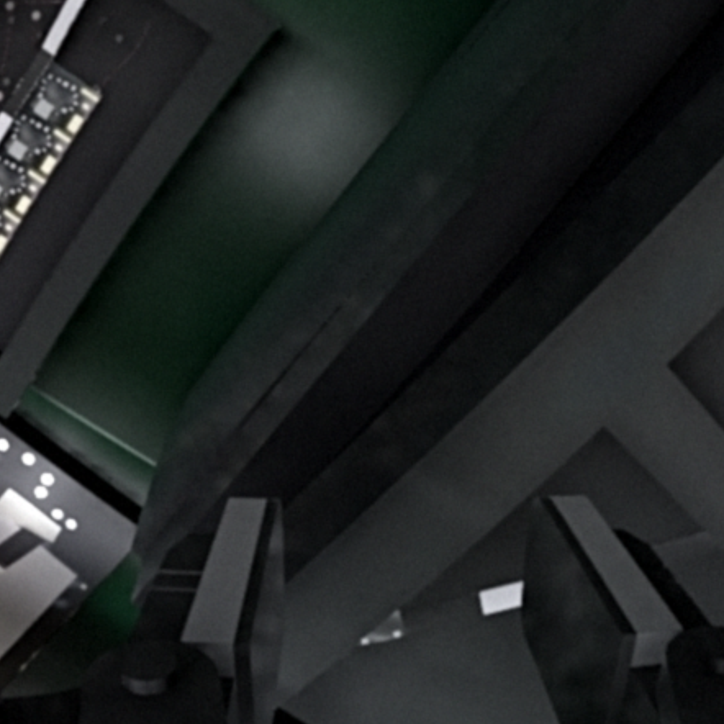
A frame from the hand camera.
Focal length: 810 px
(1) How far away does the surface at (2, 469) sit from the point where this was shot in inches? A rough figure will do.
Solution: Somewhere near 15 inches.
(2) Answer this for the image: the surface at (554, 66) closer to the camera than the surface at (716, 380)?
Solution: no
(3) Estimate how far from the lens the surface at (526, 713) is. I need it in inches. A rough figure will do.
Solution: I'd estimate 7 inches.
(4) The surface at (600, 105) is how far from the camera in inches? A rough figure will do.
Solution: Somewhere near 7 inches.
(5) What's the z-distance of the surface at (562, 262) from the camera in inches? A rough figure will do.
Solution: I'd say 6 inches.
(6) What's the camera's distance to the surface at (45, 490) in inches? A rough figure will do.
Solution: I'd say 16 inches.
